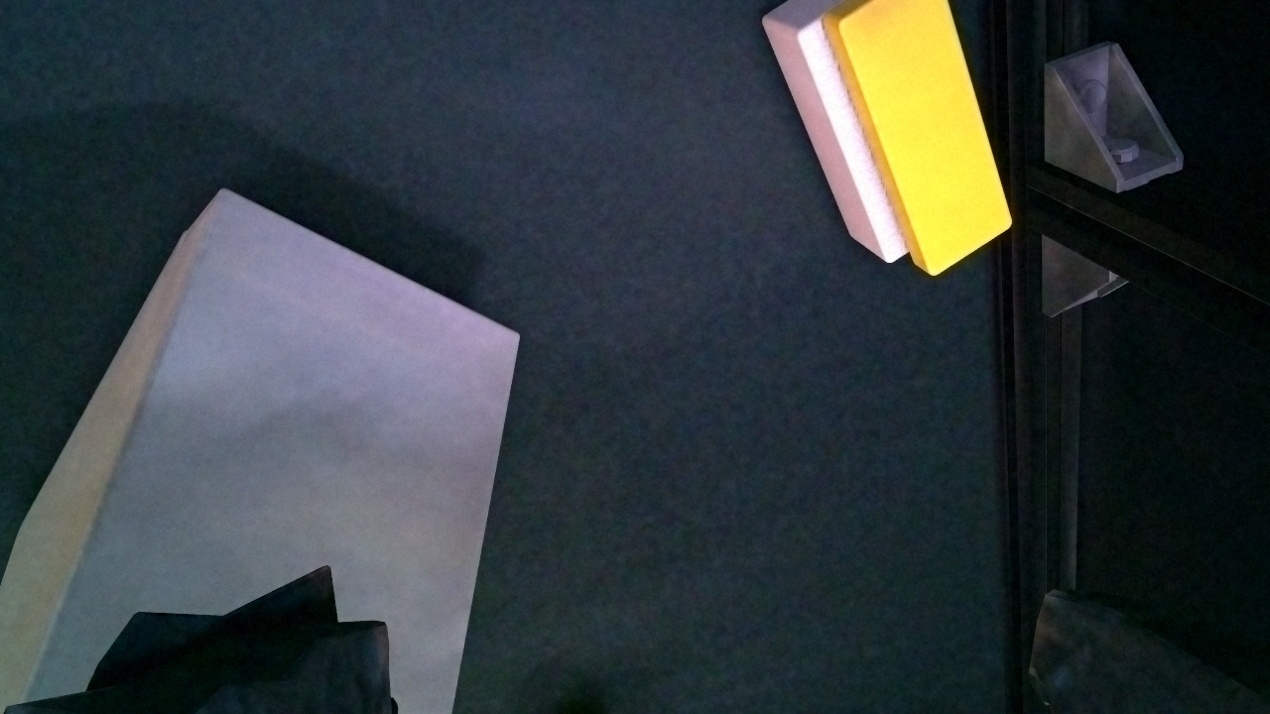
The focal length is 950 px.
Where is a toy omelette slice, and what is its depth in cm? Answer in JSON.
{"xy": [968, 208], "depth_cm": 24.3}
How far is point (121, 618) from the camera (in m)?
0.149
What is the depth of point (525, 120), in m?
0.230
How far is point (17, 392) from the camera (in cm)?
22.4
